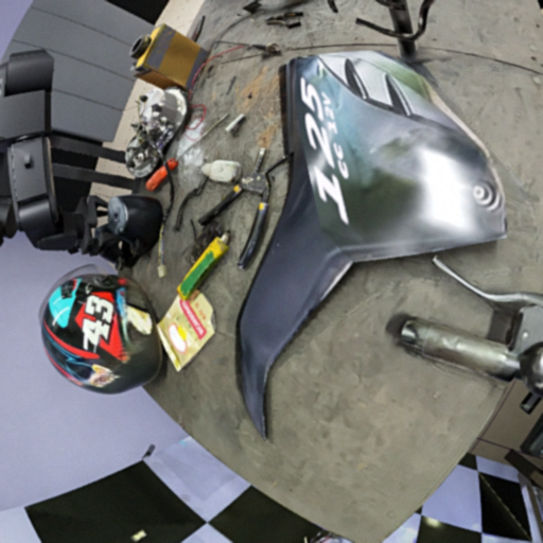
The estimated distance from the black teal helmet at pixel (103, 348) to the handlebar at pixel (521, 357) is 22 in.
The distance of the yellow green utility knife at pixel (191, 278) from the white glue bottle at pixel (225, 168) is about 7 in.
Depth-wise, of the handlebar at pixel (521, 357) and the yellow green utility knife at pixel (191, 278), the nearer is the handlebar.
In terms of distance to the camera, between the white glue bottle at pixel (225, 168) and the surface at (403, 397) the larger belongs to the white glue bottle at pixel (225, 168).
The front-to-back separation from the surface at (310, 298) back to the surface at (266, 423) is 3 in.
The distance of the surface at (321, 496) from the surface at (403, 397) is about 9 in.
